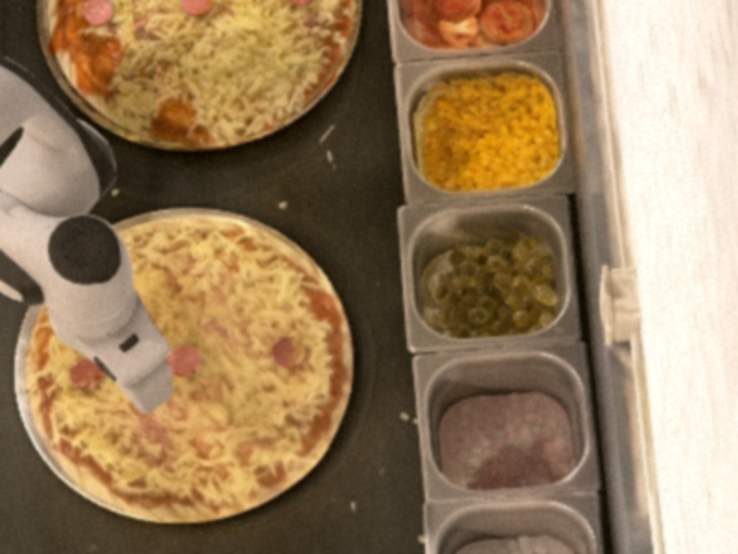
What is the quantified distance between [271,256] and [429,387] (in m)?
0.260

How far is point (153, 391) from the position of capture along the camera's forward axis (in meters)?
4.200

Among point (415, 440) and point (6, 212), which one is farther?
point (415, 440)

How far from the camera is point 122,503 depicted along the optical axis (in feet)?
14.210

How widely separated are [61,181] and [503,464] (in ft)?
1.869

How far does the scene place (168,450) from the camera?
4.354 meters

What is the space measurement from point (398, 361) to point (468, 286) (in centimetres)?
10.8

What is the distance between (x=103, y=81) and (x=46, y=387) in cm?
35.2

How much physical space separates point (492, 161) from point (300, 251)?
0.225m

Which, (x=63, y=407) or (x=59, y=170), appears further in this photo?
(x=63, y=407)

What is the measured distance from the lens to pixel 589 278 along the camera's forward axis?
14.226 feet

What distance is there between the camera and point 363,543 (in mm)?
4325

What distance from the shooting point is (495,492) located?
4.232 m

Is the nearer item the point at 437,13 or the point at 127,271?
the point at 127,271

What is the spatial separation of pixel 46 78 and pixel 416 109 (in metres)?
0.413

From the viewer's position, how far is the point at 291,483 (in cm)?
433.7

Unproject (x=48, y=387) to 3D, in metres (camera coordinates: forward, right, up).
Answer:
(4.384, -0.333, -0.115)

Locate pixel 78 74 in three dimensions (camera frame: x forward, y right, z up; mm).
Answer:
(4516, -312, 217)

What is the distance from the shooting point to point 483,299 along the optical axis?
14.343 ft

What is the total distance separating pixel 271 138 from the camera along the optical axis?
4503 mm

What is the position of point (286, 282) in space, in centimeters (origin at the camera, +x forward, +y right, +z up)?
(441.9, -8.7, -0.6)
